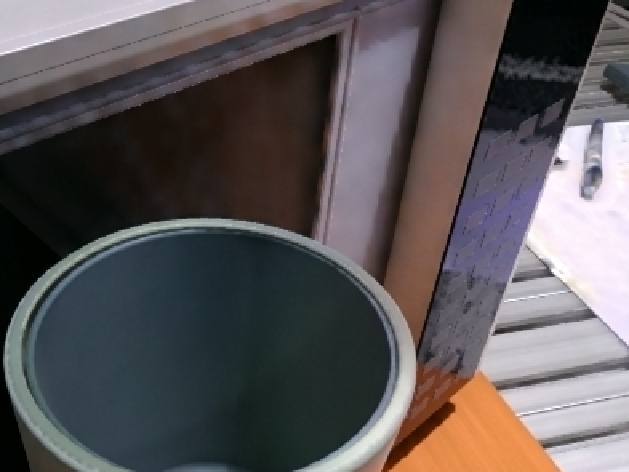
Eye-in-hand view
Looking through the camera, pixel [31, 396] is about 4.7 in away.
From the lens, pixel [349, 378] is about 6.6 in away.
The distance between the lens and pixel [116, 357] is 6.9 in.
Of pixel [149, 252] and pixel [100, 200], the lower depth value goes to pixel [149, 252].
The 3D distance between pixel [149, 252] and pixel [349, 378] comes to 2.2 in.
